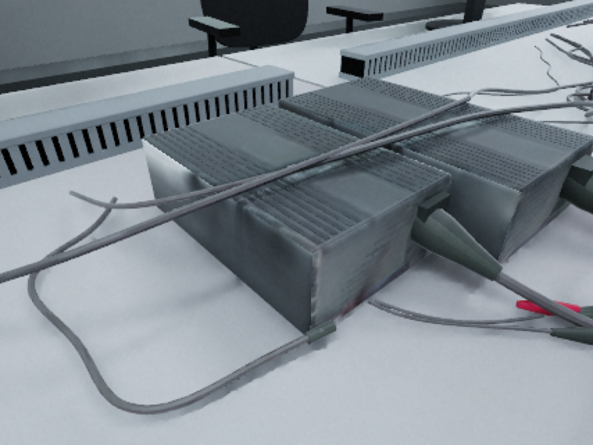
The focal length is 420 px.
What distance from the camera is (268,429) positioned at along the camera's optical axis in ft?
0.58

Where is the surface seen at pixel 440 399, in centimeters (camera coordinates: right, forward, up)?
(6.5, 18.7, -8.0)

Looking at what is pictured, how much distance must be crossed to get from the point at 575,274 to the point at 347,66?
17.84 inches

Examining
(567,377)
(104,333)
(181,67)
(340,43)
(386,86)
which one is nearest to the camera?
(567,377)

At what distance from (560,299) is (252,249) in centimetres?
17.9

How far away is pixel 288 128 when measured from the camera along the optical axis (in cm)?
30.4

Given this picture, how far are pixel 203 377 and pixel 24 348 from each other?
95 mm

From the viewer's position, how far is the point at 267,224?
7.98 inches

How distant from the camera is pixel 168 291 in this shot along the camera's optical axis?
24.6 cm

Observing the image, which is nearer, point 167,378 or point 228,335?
point 167,378

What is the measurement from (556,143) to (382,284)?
158 millimetres

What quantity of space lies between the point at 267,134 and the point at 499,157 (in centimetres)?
15.3

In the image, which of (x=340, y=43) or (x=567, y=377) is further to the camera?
(x=340, y=43)

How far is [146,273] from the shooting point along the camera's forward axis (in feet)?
0.85

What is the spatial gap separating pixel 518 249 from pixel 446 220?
79 millimetres

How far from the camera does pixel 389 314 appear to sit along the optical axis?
9.05 inches

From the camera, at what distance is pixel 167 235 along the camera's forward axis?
0.29 m

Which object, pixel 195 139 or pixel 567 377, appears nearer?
pixel 567 377

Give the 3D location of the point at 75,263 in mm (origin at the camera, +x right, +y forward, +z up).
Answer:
(-141, 267, -26)

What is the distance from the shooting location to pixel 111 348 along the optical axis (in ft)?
0.69

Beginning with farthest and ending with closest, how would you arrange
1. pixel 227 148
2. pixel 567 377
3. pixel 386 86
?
pixel 386 86 → pixel 227 148 → pixel 567 377

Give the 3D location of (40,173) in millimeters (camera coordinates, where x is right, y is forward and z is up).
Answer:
(-222, 362, 43)

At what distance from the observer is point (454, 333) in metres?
0.22
